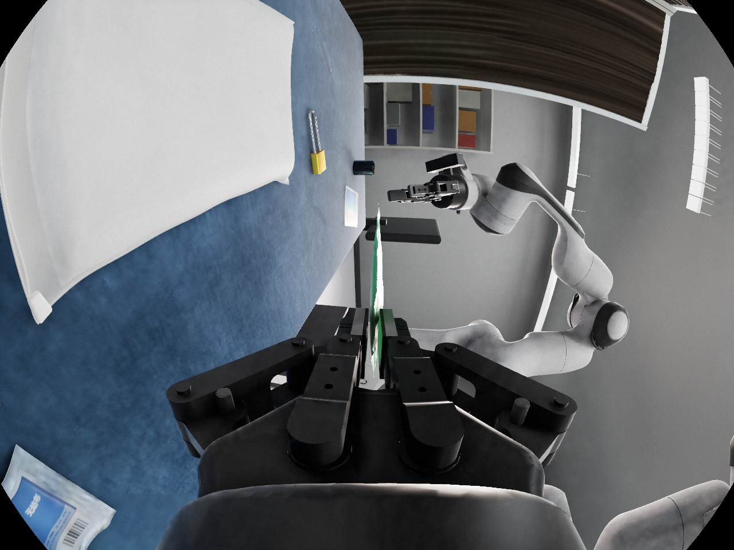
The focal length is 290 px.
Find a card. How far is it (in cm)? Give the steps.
Pixel: (351, 196)
Edge pixels: (350, 226), (351, 189)
Size in the image = √((351 − 350)² + (226 − 189)²) = 37 px
True size ≈ 9.1 cm
Distance = focal length × true size ÷ size in the image = 290 × 9.1 ÷ 37 = 71.3 cm
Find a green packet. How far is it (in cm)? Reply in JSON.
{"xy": [378, 293], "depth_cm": 15.4}
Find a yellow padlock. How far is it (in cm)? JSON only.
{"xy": [319, 153], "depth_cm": 40.3}
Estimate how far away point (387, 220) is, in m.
1.812
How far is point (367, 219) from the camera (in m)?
1.727
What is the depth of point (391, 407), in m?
0.075
